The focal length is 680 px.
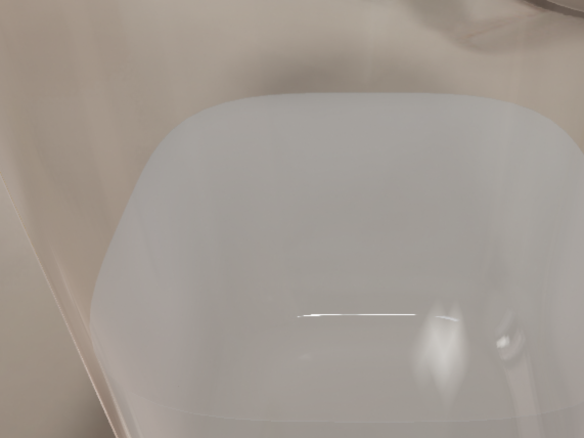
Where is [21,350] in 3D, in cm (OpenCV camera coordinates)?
(-6.4, 3.2, 17.1)

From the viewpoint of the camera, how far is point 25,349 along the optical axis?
0.562ft

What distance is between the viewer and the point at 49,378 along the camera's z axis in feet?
0.54

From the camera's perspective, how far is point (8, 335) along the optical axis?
6.91 inches

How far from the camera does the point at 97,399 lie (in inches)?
6.21

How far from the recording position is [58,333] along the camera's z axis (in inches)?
6.88

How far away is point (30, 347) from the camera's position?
0.17 metres

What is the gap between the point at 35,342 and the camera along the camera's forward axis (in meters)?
0.17

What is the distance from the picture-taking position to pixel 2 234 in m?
0.21

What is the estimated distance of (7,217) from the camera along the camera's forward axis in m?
0.21
